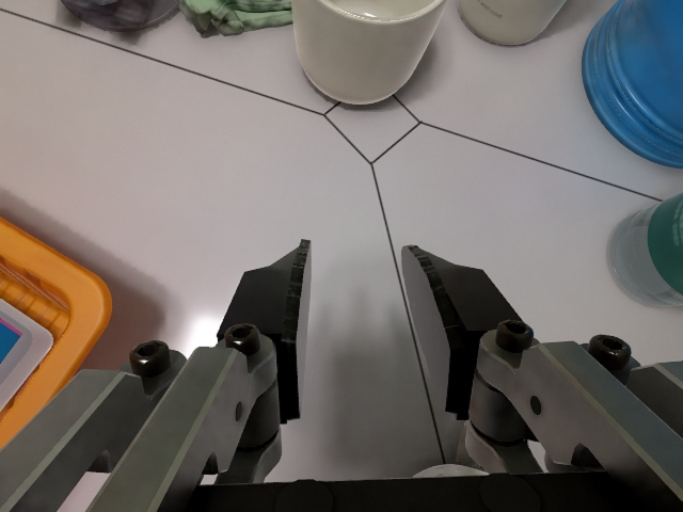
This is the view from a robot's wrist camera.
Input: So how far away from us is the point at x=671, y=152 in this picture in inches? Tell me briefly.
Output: The point at x=671, y=152 is at a depth of 10.5 inches.
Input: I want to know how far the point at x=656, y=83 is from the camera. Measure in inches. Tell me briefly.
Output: Relative to the camera, the point at x=656, y=83 sits at a depth of 9.6 inches.
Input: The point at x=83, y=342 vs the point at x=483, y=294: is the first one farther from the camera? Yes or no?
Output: Yes.
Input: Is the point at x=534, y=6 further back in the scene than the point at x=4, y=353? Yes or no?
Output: Yes.
